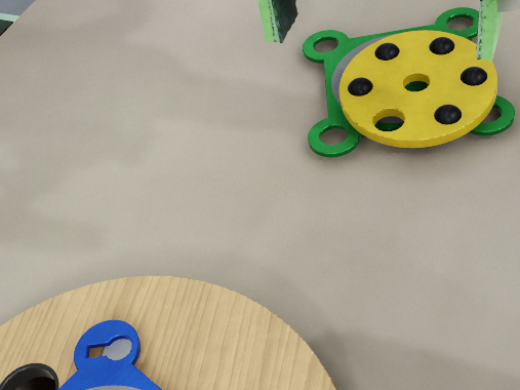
What would you say the width of the yellow disc is (cm)?
About 7.4 centimetres.

depth of the yellow disc
Answer in cm.
About 40.9 centimetres.

